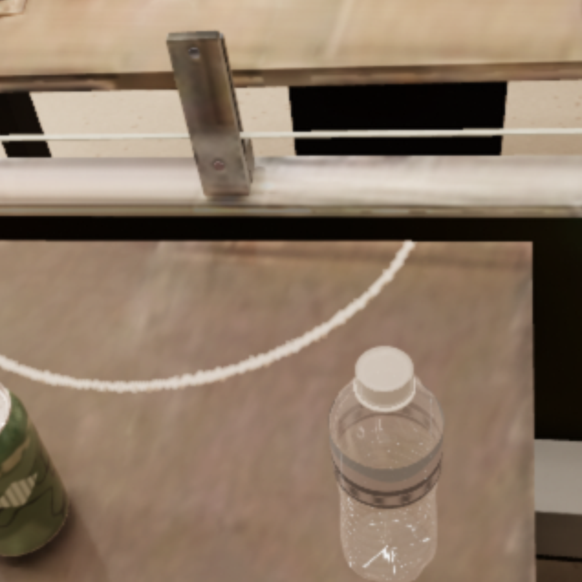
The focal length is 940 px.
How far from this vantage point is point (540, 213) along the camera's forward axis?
877 mm

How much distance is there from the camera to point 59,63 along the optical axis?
117.7 cm

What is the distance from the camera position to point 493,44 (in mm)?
1122

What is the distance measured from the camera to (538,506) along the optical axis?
108.9 centimetres

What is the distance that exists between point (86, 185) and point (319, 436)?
41.4cm

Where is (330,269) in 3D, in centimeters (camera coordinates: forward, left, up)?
(78.0, -3.3, 1.8)

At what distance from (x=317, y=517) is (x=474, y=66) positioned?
665 mm

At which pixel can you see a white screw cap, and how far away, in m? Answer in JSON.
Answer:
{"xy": [377, 374], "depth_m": 0.463}

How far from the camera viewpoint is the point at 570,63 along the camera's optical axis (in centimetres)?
109.0

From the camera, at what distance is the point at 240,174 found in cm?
89.3

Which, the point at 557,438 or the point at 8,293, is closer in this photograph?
the point at 8,293

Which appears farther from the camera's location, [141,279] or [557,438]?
[557,438]

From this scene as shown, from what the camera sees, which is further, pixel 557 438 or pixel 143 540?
pixel 557 438

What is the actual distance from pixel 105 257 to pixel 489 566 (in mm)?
417

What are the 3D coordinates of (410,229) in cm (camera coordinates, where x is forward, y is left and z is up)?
(91.4, -11.7, 6.0)

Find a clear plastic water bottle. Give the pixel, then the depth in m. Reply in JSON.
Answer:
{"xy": [390, 522], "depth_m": 0.524}

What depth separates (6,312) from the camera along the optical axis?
0.781 meters

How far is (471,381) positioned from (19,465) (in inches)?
12.74

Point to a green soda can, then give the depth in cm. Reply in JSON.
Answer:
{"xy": [2, 452], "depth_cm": 54.9}

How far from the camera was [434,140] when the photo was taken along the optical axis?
159.3 cm
